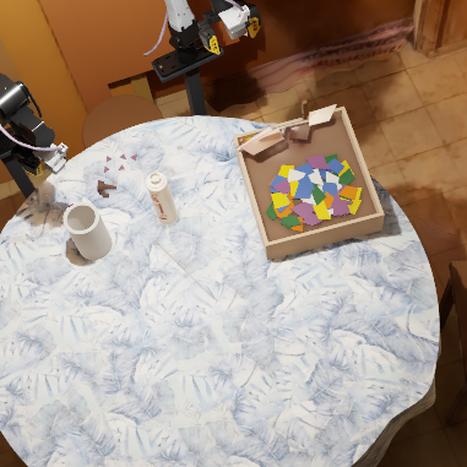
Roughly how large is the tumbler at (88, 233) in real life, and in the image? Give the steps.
Real span ≈ 17.1 cm
Opposite edges: (74, 204), (101, 258)
Apparent span = √((101 − 74)² + (258 − 204)²) = 60 px
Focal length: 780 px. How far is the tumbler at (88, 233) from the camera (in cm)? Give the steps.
Distance = focal length × real span ÷ apparent span = 780 × 17.1 ÷ 60 = 222.3 cm
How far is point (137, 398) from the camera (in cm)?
201.9
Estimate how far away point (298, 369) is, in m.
2.003
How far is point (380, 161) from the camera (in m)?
3.059
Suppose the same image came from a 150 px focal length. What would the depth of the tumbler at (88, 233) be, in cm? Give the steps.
Distance = focal length × real span ÷ apparent span = 150 × 17.1 ÷ 60 = 42.8 cm
